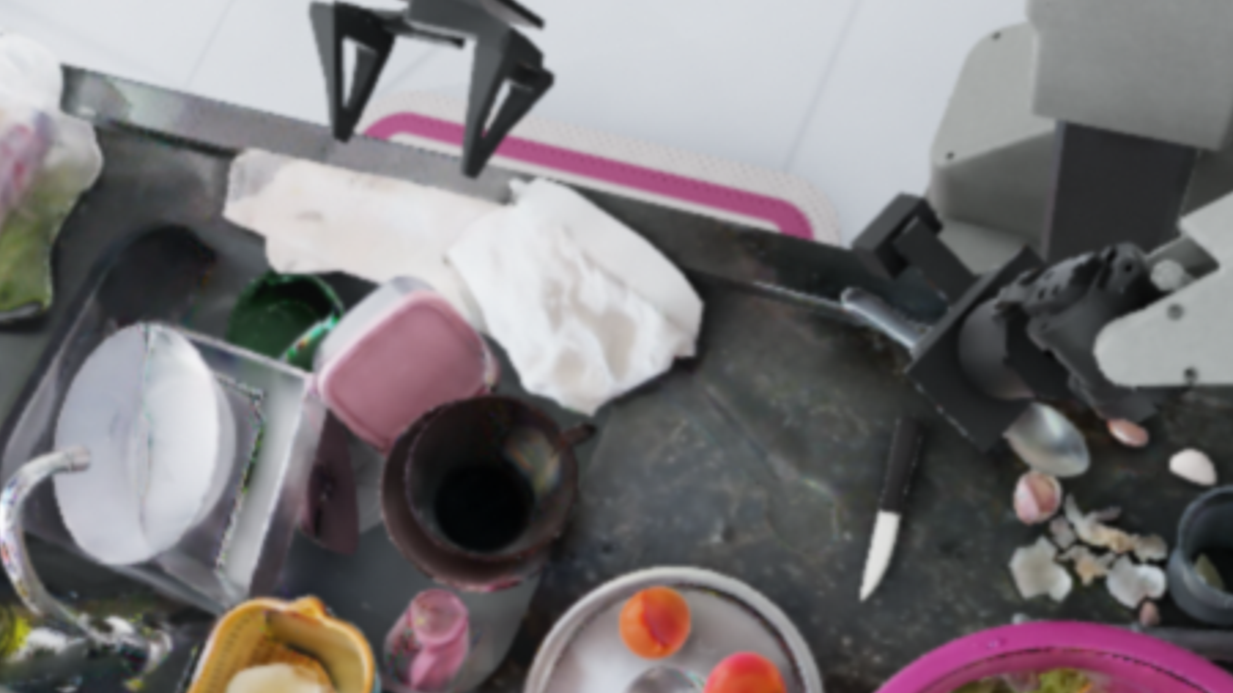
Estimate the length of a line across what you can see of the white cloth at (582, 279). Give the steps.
True size ≈ 14.6 cm
Edges: (493, 334), (646, 241)
Apparent size = sqrt((646 - 493)^2 + (334 - 241)^2) = 179 px
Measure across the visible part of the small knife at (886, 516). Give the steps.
True size ≈ 13.9 cm
Edges: (867, 597), (912, 416)
Apparent size = sqrt((912 - 867)^2 + (597 - 416)^2) = 187 px
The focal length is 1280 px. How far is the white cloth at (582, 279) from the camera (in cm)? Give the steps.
Depth = focal length * true size / apparent size = 1280 * 14.6 / 179 = 104.4 cm
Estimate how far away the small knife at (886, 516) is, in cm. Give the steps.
Depth = focal length * true size / apparent size = 1280 * 13.9 / 187 = 95.1 cm
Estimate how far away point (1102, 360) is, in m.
0.567
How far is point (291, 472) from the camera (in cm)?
108.5
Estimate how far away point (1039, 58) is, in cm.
104.9
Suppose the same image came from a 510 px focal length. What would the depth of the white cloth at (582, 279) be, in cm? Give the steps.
Depth = focal length * true size / apparent size = 510 * 14.6 / 179 = 41.6 cm
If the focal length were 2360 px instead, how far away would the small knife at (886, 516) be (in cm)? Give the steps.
Depth = focal length * true size / apparent size = 2360 * 13.9 / 187 = 175.4 cm
